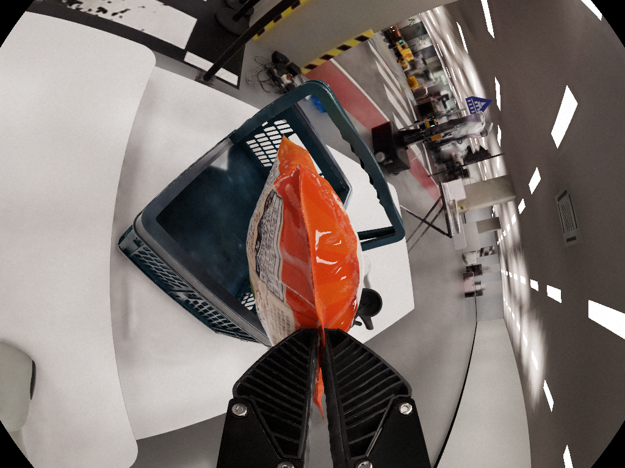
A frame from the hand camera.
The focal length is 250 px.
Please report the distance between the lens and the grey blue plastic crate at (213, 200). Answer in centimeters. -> 38.4cm
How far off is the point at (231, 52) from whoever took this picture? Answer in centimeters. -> 103.9cm
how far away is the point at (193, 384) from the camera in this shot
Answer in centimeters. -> 29.1cm
